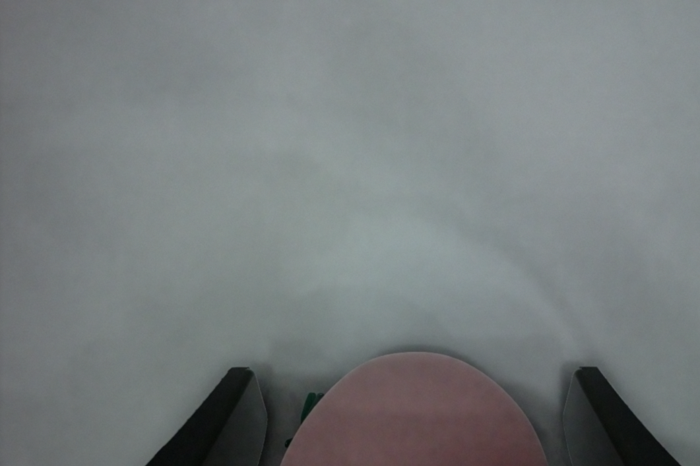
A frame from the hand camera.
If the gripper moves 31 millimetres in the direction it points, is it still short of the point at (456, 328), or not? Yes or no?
no
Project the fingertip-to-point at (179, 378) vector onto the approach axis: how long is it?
around 8 millimetres
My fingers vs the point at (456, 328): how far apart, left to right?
right: 12 millimetres
